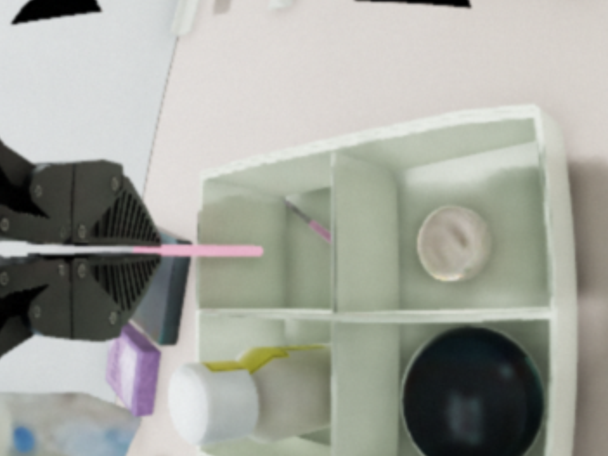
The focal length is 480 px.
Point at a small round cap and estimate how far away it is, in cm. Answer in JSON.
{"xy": [465, 240], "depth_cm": 19.1}
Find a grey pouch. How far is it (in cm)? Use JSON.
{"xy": [59, 422], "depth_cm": 37.3}
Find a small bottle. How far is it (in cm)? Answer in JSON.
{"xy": [293, 401], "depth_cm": 19.5}
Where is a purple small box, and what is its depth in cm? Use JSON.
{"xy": [134, 351], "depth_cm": 38.8}
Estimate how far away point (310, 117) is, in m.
0.292
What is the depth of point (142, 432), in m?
0.407
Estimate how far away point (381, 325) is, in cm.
21.2
